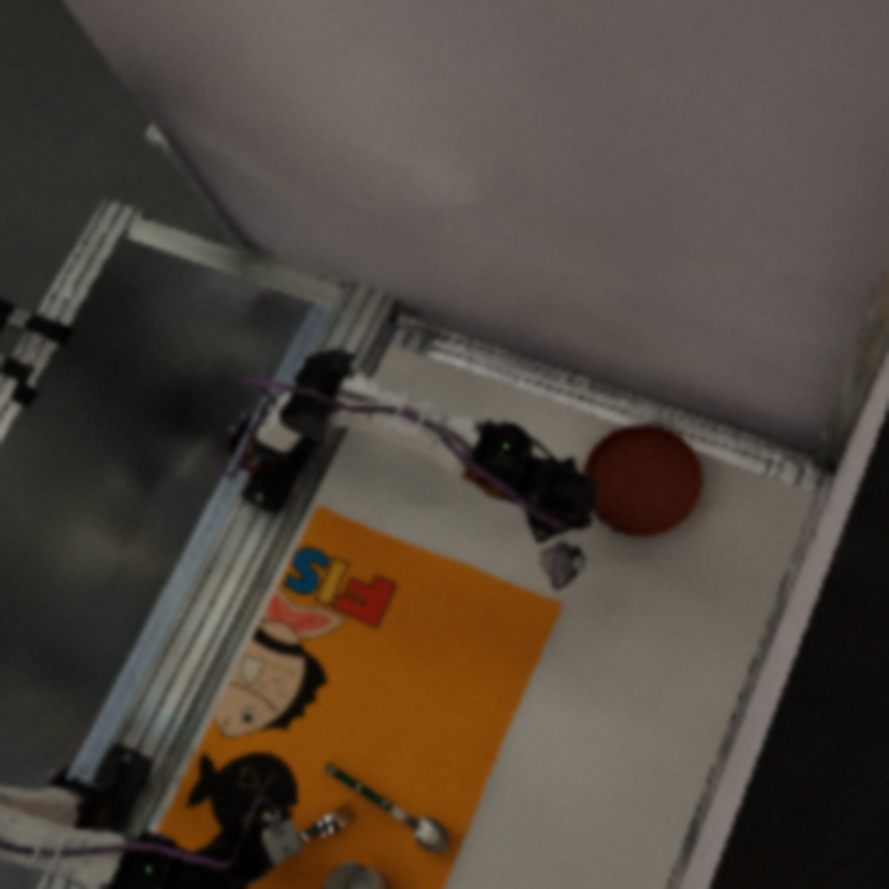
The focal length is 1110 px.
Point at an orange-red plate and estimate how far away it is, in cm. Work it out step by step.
Pixel: (631, 502)
Edge pixels: (635, 424), (654, 534)
Span in pixels = sqrt((654 - 635)^2 + (534 - 424)^2) = 112 px
Real span: about 17.2 cm
Depth = focal length * real span / span in pixels = 1110 * 17.2 / 112 = 170.5 cm
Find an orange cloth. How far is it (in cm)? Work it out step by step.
Pixel: (453, 670)
Edge pixels: (226, 693), (480, 797)
Span in pixels = sqrt((480 - 226)^2 + (797 - 693)^2) = 274 px
Real span: about 41.4 cm
Depth = focal length * real span / span in pixels = 1110 * 41.4 / 274 = 167.7 cm
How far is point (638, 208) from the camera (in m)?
1.256
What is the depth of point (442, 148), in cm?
131.9
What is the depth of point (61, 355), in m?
1.927
